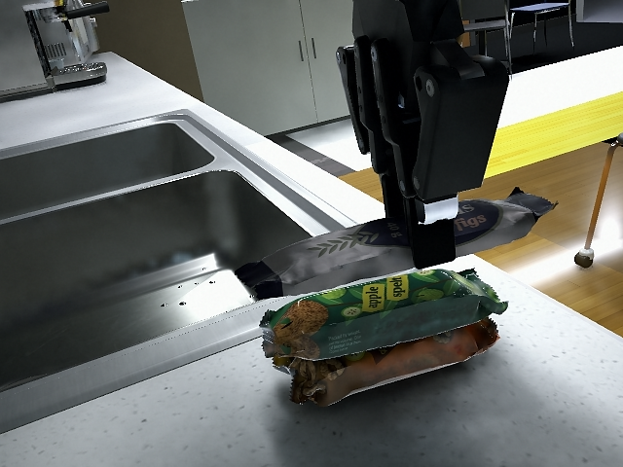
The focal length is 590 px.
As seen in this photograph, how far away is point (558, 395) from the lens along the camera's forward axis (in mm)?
293

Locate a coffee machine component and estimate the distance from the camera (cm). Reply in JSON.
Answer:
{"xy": [86, 76], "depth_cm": 165.1}

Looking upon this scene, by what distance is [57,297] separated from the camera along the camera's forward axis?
2.383 feet

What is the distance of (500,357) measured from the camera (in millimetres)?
327

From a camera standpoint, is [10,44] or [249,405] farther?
[10,44]

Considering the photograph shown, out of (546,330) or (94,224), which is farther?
(94,224)

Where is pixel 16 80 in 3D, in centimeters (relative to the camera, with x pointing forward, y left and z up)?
(161.5, 79.2, 41.2)

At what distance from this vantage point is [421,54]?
0.732 ft

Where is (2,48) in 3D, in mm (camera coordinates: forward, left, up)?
(1582, 811, 487)

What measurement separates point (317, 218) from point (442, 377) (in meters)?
0.260

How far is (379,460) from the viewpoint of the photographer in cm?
27.4

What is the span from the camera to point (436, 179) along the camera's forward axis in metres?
0.232

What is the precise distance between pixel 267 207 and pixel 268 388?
324 mm

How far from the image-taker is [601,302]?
183.1cm

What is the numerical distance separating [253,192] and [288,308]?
370mm

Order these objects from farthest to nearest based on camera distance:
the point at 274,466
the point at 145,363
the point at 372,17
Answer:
the point at 145,363 → the point at 274,466 → the point at 372,17

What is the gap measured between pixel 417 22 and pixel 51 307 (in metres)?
0.636

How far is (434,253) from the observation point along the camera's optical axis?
0.914 ft
